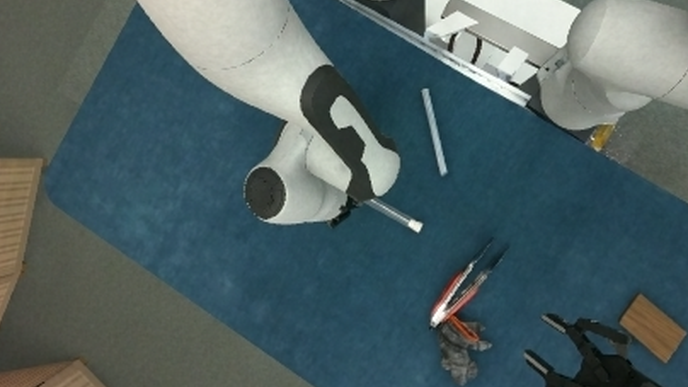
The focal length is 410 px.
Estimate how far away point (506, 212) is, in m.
0.858
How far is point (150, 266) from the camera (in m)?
0.929
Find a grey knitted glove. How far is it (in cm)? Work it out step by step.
Pixel: (448, 333)
Edge pixels: (447, 369), (472, 320)
Apparent size = √((472 - 447)² + (369 - 320)²) = 55 px
True size ≈ 11.3 cm
Depth = focal length × true size / apparent size = 410 × 11.3 / 55 = 84.2 cm
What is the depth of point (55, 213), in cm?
175.9
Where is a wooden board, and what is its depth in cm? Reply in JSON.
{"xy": [644, 311], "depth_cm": 81.5}
